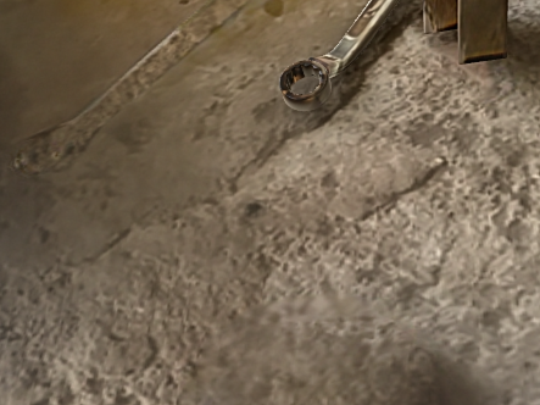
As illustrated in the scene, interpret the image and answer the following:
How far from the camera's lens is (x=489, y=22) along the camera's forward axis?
0.499m

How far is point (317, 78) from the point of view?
1.776 feet

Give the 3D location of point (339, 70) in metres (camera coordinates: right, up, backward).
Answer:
(0.037, 0.071, -0.547)

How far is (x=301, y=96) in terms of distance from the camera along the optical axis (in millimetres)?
526

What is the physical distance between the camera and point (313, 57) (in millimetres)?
540

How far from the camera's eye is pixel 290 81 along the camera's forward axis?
0.540 m

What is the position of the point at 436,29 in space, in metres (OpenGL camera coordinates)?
(0.091, 0.094, -0.552)

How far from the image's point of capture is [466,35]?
0.501 m

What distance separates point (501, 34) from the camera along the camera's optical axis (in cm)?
50.4

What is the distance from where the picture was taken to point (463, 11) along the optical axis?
0.495 m

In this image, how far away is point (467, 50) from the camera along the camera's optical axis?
1.655ft

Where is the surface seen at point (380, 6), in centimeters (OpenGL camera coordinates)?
(6.2, 10.9, -56.4)
